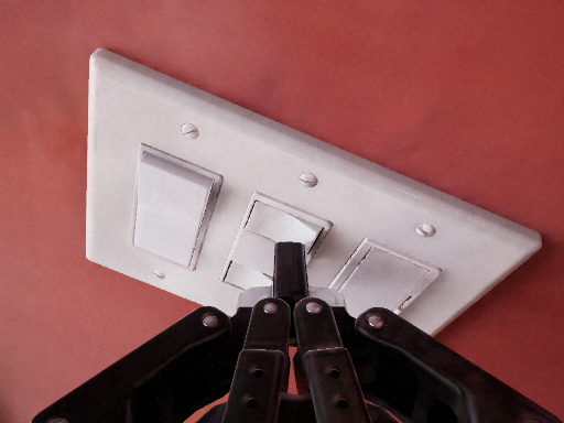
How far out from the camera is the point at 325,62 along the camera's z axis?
14.7 centimetres

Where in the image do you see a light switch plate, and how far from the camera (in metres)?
(345, 207), 0.176 metres

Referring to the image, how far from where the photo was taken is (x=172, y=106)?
0.16m

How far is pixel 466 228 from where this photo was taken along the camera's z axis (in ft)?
0.55

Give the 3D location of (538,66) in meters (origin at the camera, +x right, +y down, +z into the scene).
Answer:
(0.071, -0.040, 0.132)

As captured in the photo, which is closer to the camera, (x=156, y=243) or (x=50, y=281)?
(x=156, y=243)

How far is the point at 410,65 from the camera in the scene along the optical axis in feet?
0.46

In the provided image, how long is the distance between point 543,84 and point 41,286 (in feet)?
0.94

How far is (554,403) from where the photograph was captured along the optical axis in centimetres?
24.3

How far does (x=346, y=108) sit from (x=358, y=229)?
0.05 m

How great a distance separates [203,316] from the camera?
14.2cm

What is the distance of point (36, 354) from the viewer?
37.2cm

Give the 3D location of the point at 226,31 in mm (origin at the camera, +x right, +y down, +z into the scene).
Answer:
(-17, -56, 148)

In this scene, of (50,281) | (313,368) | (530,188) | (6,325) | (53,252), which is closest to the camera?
(313,368)

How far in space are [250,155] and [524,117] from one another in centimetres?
8.8

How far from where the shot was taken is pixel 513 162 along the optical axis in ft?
0.51

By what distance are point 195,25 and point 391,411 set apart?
0.13 m

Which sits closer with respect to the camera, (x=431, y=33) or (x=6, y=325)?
(x=431, y=33)
